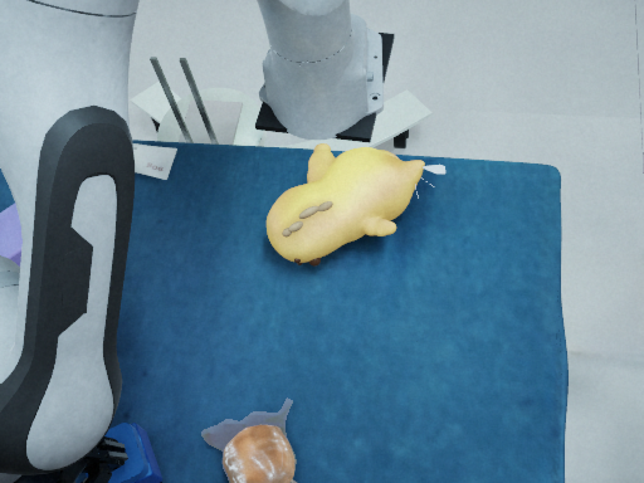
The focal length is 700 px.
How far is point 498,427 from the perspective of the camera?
78.6 centimetres

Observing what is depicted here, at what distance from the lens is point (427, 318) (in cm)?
85.7

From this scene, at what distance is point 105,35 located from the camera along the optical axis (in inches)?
15.81

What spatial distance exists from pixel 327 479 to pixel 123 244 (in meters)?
0.445

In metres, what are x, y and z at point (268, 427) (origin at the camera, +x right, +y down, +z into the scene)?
(-0.060, 0.209, 0.789)

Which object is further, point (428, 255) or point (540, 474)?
point (428, 255)

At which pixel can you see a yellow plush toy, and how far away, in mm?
(320, 211), 843 mm

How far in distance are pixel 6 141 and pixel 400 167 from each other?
550 millimetres

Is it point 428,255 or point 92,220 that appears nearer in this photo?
point 92,220

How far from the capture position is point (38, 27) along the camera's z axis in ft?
1.236

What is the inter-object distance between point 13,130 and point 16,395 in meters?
0.162

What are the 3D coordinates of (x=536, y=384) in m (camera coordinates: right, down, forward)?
(0.246, 0.164, 0.805)

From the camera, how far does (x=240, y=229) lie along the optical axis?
3.105 feet

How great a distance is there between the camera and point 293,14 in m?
0.820

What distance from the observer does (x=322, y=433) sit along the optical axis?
802 mm

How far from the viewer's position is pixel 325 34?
0.855 m

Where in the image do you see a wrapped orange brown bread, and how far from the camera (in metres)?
[263, 439], 0.781 metres

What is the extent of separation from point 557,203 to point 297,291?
358 millimetres

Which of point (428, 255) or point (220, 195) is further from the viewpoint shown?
point (220, 195)
